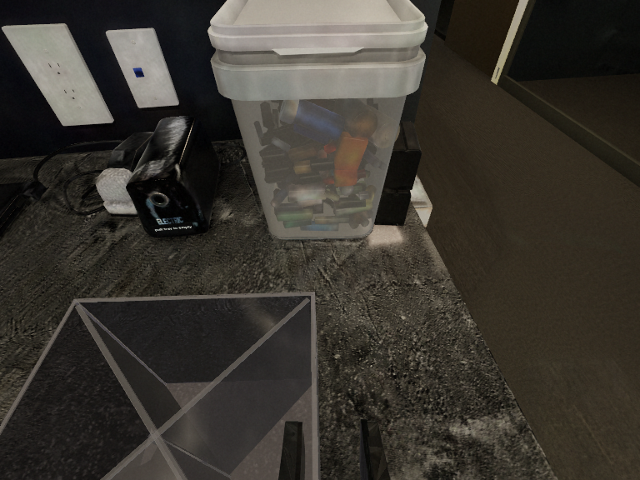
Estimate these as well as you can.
* **the surface at 172,238 approach depth from fingertips:** 32.2 cm
* **finger alignment to the black electric sharpener @ 175,156:** Left 19.0 cm, up 13.6 cm
* **the surface at 172,238 vertical displacement from end effector boresight, wrist camera:** Up 2.5 cm
